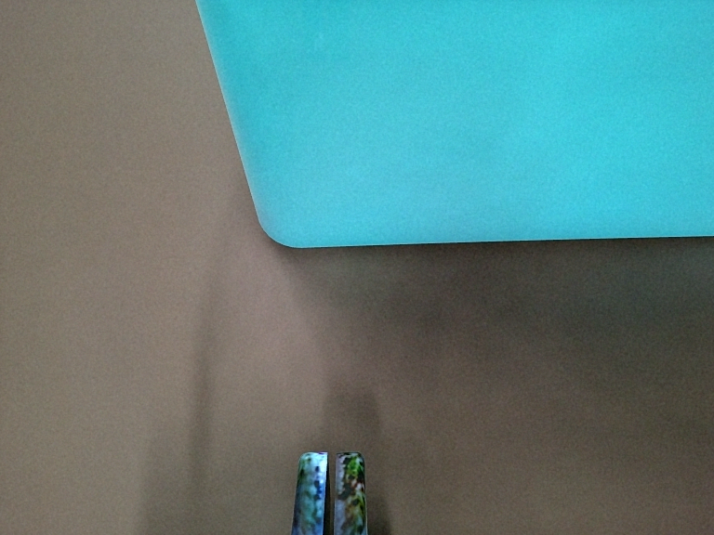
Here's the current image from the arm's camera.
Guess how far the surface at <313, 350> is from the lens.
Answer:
0.132 m
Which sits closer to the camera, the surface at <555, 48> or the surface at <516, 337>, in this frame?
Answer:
The surface at <555, 48>
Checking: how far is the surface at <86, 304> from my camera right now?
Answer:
0.136 m
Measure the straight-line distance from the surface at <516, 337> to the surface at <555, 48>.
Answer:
0.091 m
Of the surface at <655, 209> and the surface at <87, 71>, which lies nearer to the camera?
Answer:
The surface at <655, 209>
